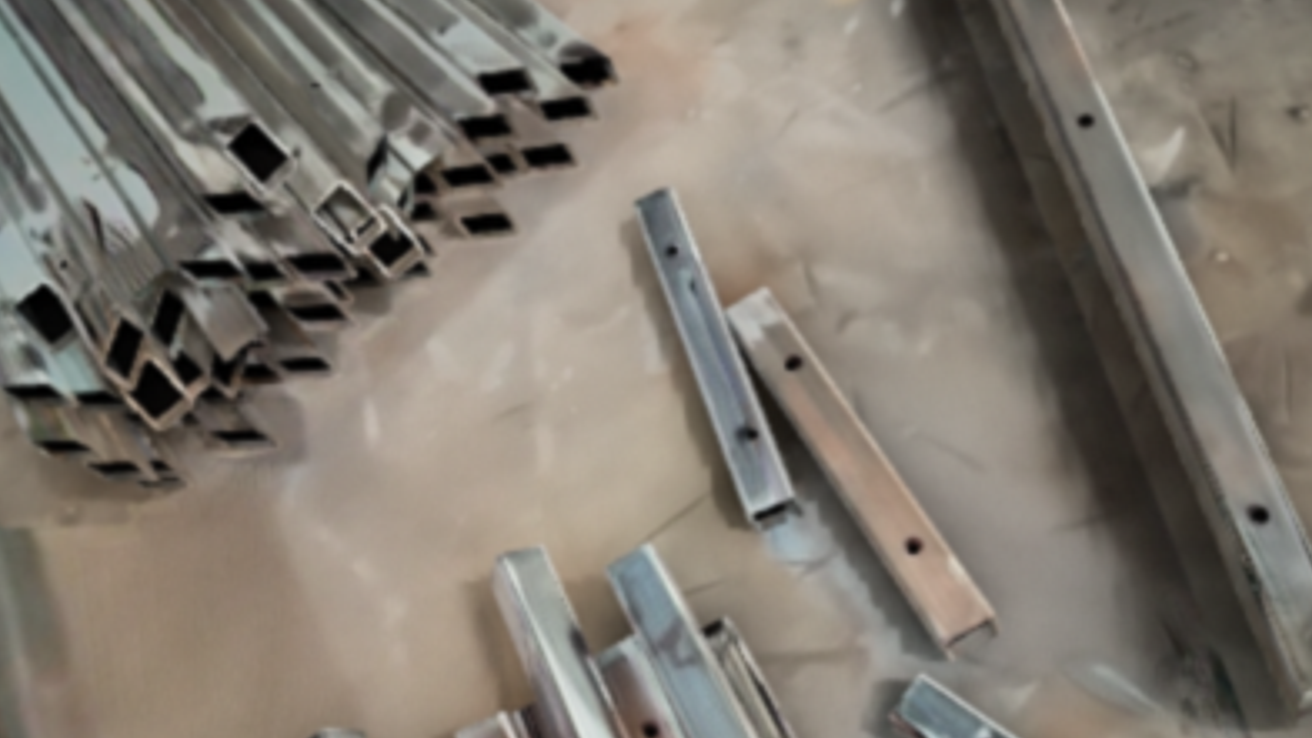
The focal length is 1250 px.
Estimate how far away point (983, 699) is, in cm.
33.2
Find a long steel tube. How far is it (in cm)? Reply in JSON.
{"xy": [238, 11], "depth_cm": 45.9}
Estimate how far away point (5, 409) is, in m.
0.501
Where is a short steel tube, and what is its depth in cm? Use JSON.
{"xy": [933, 582], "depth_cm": 33.3}
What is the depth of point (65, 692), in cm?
43.1
